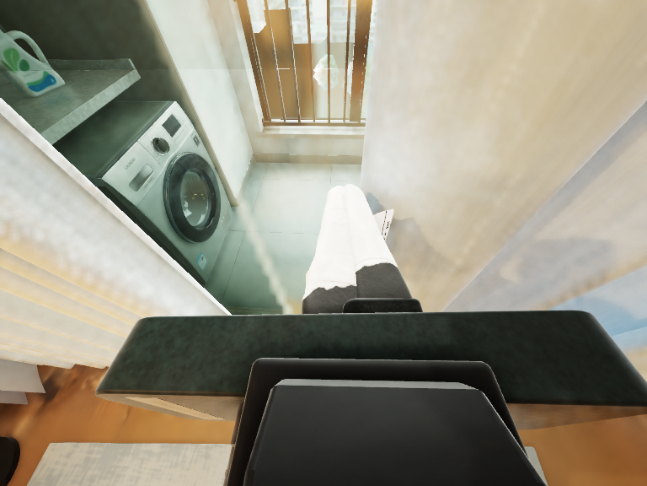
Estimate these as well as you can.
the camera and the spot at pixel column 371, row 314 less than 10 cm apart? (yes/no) yes
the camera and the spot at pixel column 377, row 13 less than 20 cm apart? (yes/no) yes
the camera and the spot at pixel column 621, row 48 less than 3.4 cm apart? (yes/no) no
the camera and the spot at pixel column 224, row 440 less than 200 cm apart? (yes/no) yes
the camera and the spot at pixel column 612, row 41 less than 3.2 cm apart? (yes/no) no
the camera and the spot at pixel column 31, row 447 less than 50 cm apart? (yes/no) no
